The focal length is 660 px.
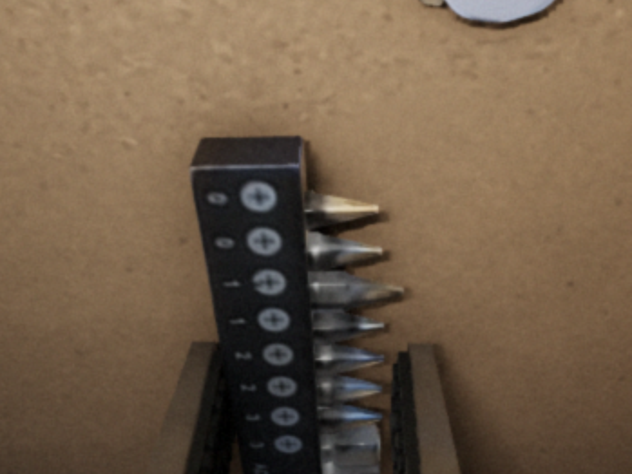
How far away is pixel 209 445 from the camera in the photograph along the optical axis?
114mm

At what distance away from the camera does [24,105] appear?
10.8 centimetres

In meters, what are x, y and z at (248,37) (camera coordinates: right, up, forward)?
(-0.010, 0.030, 0.100)

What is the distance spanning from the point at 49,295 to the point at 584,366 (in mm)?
110

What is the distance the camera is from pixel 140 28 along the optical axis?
3.92 inches

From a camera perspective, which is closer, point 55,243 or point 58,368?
point 55,243

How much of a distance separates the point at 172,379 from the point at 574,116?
3.83 inches

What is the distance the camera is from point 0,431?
0.520 ft

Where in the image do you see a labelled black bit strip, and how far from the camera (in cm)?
(283, 284), 11.1 cm

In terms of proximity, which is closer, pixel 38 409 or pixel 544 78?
pixel 544 78

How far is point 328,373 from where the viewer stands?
4.96 inches

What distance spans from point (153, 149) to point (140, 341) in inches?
1.81

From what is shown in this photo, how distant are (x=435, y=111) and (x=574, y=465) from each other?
0.339ft

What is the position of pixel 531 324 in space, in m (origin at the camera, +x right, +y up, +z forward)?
(0.044, -0.018, 0.134)

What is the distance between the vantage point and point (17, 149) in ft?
0.37

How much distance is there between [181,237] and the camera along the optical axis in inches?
4.85

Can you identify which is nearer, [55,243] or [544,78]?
[544,78]

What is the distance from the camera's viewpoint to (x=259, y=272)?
11.0 centimetres
